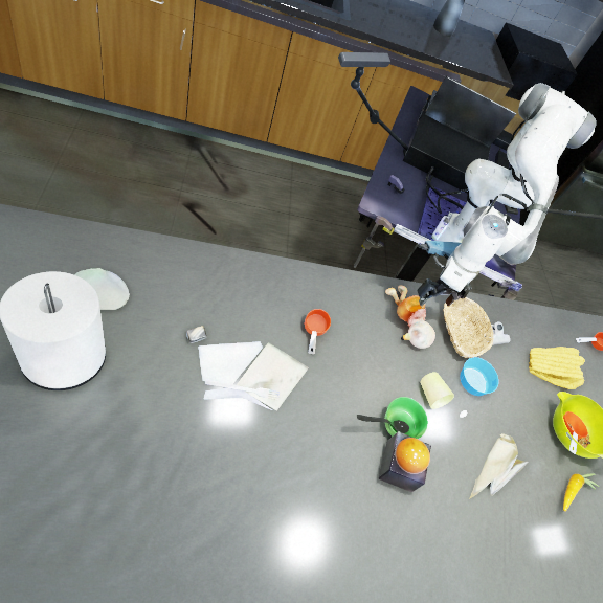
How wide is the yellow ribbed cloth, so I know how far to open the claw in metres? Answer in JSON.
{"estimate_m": 0.17}

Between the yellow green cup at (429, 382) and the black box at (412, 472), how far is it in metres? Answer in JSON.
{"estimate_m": 0.29}

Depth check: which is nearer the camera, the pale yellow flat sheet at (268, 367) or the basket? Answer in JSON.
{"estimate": "pale yellow flat sheet"}

